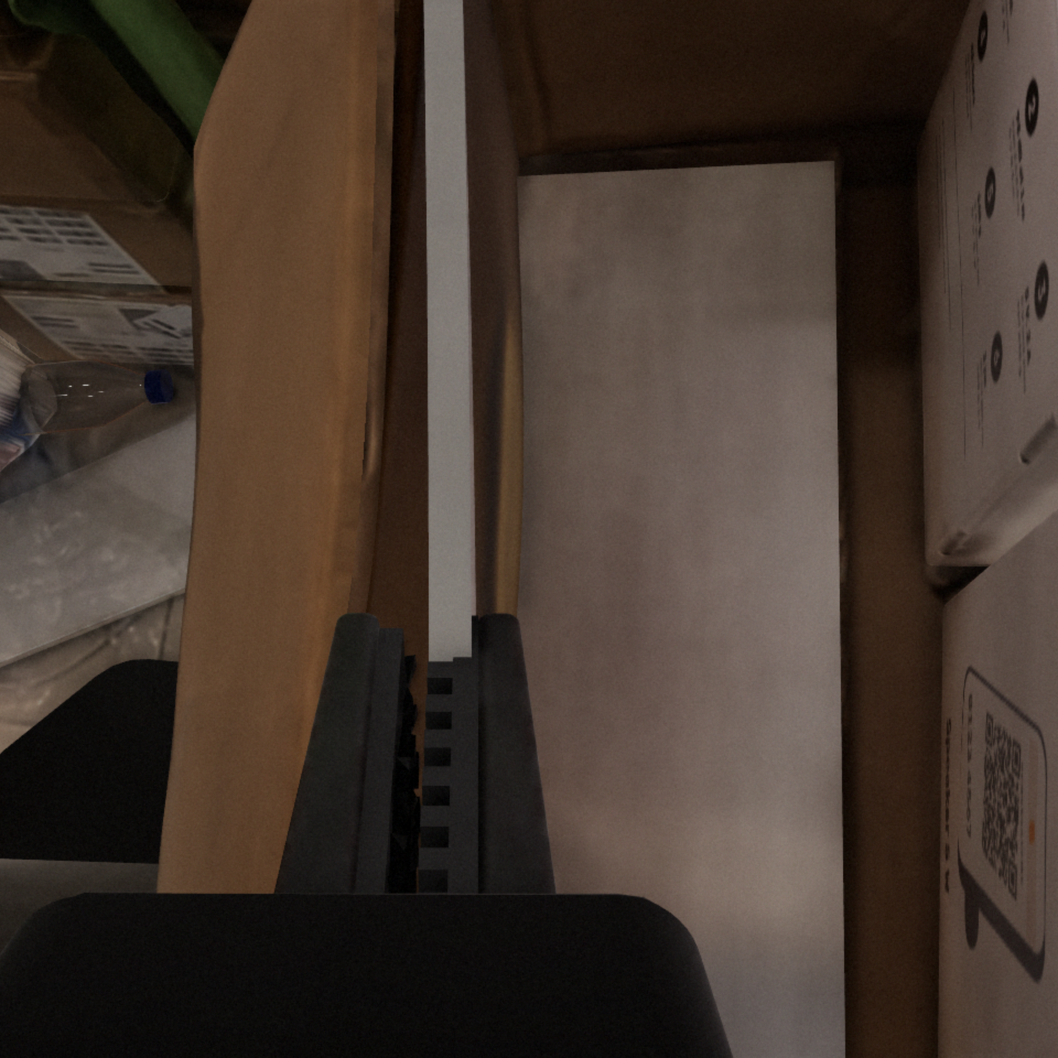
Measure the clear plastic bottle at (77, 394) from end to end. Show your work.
True size ≈ 11.5 cm
Edge pixels: (18, 400), (144, 388)
Size in pixels = √((144 − 18)² + (400 − 388)²) = 127 px
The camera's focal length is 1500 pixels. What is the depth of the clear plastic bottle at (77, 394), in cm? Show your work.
Distance = focal length × true size ÷ size in pixels = 1500 × 11.5 ÷ 127 = 135.8 cm
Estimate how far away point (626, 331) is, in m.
0.430
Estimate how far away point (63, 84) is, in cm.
88.8
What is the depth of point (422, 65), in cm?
29.2
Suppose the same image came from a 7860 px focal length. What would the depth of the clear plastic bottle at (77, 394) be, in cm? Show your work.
Distance = focal length × true size ÷ size in pixels = 7860 × 11.5 ÷ 127 = 711.7 cm
